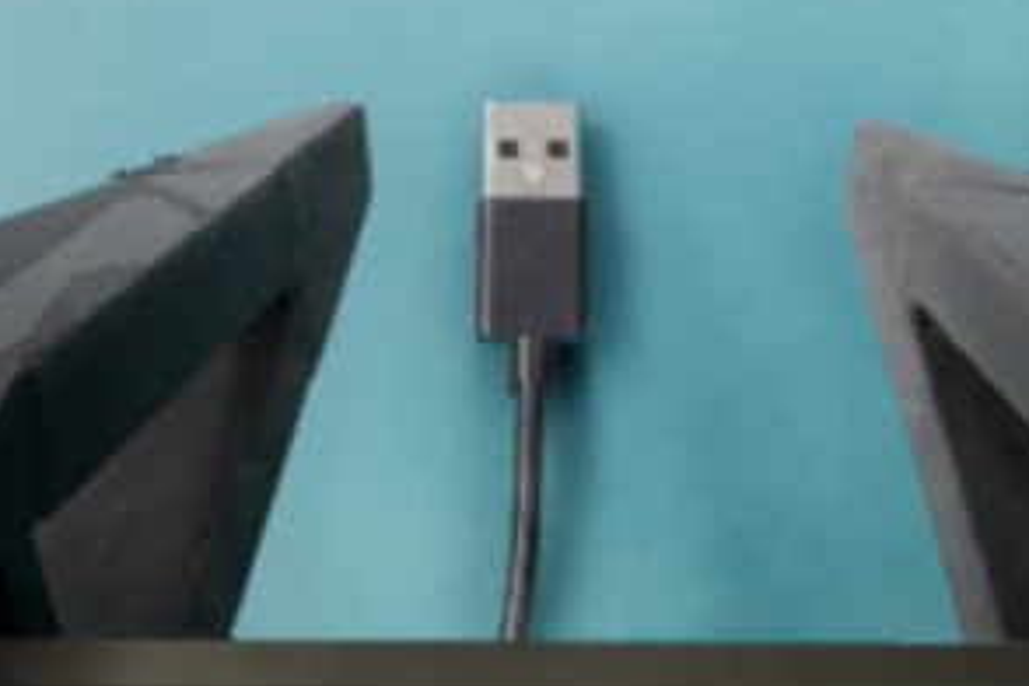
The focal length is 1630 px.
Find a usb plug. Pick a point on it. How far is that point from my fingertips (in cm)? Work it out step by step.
Where the fingertips would meet: pixel (610, 147), depth ≈ 16.3 cm
Usb plug: pixel (554, 274), depth ≈ 20.3 cm
Ahead = object depth - fingertip depth = 20.3 - 16.3 = 4.0 cm
Right of the fingertips ≈ -1.0 cm
Down from the fingertips ≈ 1.6 cm
Total distance = sqrt(ahead^2 + right^2 + down^2) = sqrt(4.0^2 + (-1.0)^2 + 1.6^2) = 4.4 cm
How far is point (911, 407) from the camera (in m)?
0.149
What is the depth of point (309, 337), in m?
0.150
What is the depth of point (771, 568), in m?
0.203
